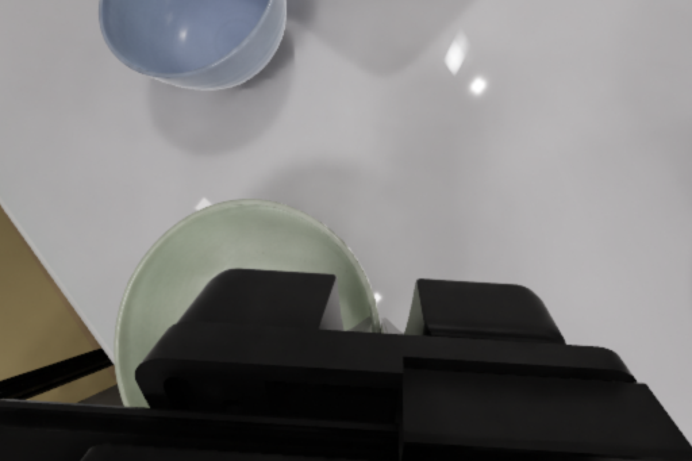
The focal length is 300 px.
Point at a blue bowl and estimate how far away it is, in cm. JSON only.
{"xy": [203, 20], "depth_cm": 26.0}
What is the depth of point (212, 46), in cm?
25.8
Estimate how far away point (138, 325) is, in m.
0.155
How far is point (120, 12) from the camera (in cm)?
22.3
